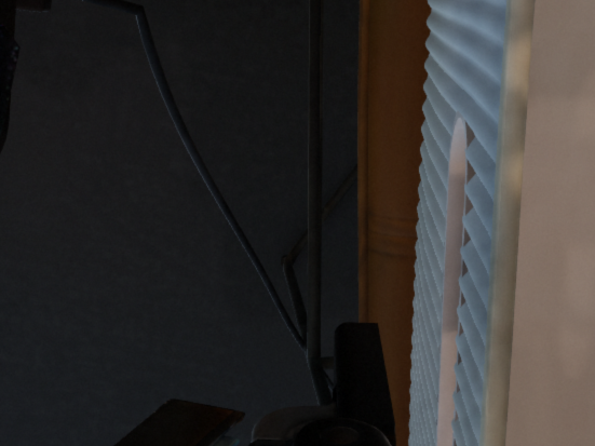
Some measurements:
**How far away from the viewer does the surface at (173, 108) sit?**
Approx. 51.3cm.

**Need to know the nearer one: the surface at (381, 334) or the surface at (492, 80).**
The surface at (492, 80).

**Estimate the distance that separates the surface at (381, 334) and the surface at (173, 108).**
Approx. 21.1cm.

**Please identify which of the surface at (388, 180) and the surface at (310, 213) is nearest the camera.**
The surface at (388, 180).

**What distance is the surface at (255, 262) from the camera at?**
Approx. 71.3cm.

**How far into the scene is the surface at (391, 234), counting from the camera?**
Approx. 34.5cm.

